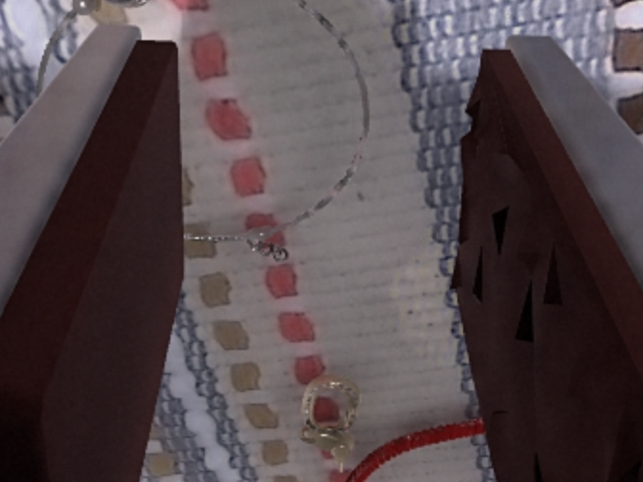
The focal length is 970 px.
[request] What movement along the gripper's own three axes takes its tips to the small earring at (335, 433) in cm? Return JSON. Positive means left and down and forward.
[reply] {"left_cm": -0.7, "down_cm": 11.4, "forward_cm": 9.7}
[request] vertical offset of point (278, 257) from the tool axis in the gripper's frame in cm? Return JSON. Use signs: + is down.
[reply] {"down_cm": 6.4}
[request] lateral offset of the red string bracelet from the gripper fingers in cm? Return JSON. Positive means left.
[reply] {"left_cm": -1.3}
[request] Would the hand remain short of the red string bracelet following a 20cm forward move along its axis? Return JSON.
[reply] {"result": false}
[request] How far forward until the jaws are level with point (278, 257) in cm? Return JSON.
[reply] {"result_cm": 9.1}
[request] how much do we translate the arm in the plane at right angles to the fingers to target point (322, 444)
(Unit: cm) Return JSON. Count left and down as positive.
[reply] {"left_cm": -0.4, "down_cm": 11.7}
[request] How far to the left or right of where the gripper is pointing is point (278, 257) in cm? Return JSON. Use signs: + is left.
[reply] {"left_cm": 0.6}
